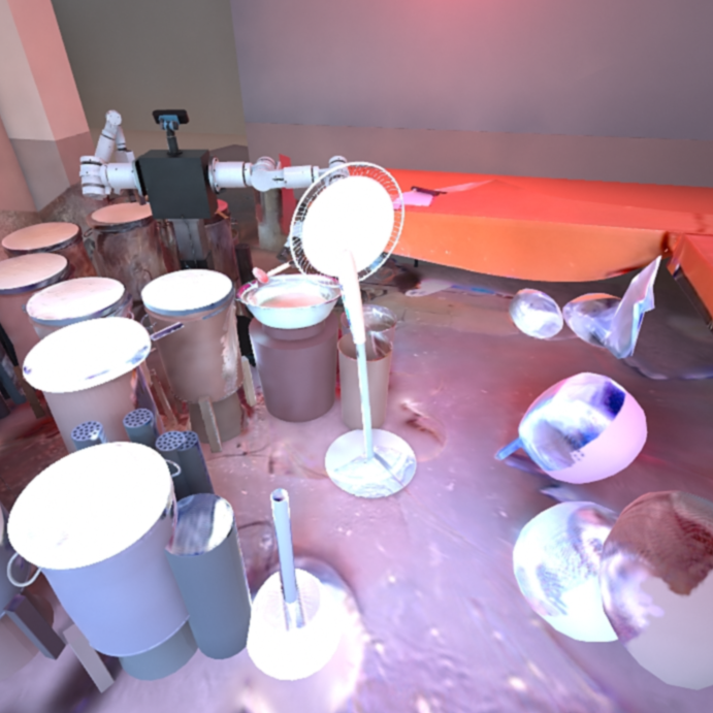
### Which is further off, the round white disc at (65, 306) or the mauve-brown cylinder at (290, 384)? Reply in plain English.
Between the mauve-brown cylinder at (290, 384) and the round white disc at (65, 306), the one that lies farther from the camera is the mauve-brown cylinder.

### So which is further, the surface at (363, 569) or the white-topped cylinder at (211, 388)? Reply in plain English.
Of the surface at (363, 569) and the white-topped cylinder at (211, 388), the one farther from the camera is the white-topped cylinder at (211, 388).

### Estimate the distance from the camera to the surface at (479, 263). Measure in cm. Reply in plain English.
The z-distance from the camera to the surface at (479, 263) is 306 cm.

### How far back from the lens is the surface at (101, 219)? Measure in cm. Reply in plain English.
From where the picture was taken, the surface at (101, 219) is about 283 cm away.

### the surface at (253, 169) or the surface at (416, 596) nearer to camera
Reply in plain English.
Of the surface at (253, 169) and the surface at (416, 596), the lower depth value goes to the surface at (416, 596).

